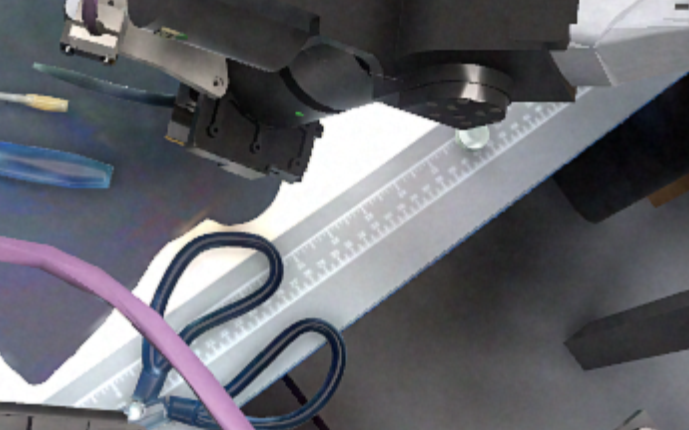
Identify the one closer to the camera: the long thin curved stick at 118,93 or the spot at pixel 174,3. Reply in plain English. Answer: The spot at pixel 174,3 is nearer the lens.
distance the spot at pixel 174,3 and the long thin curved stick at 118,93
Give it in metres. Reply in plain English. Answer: I get 0.227 m.
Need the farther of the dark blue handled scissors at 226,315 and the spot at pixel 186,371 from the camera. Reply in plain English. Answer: My answer is the dark blue handled scissors at 226,315.
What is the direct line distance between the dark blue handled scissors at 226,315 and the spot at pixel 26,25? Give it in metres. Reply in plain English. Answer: Estimated: 0.207 m.
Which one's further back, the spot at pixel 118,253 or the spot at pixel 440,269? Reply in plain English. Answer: The spot at pixel 440,269, by depth.
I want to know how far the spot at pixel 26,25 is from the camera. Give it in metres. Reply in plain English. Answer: 0.748 m from the camera.
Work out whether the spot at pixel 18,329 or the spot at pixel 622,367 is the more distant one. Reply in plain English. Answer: The spot at pixel 622,367.
